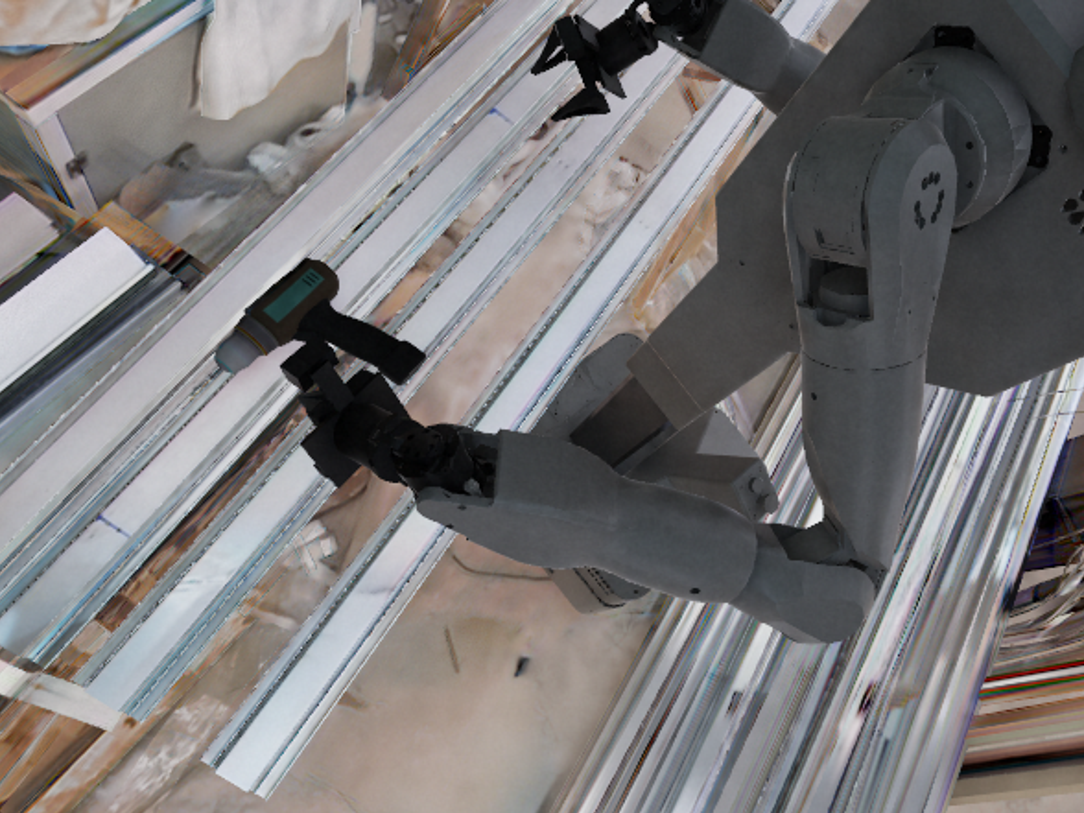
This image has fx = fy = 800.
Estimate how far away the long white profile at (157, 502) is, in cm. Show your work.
Actual size ≈ 8.8 cm
Edge pixels: (123, 470), (179, 523)
Apparent size = √((179 − 123)² + (523 − 470)²) = 77 px
Depth = focal length × actual size ÷ apparent size = 800 × 8.8 ÷ 77 = 91.4 cm
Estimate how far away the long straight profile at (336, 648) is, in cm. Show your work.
Actual size ≈ 8.6 cm
Edge pixels: (302, 623), (361, 667)
Apparent size = √((361 − 302)² + (667 − 623)²) = 74 px
Depth = focal length × actual size ÷ apparent size = 800 × 8.6 ÷ 74 = 93.0 cm
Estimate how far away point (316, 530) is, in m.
1.789
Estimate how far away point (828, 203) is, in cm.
64.5
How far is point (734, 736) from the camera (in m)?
1.843
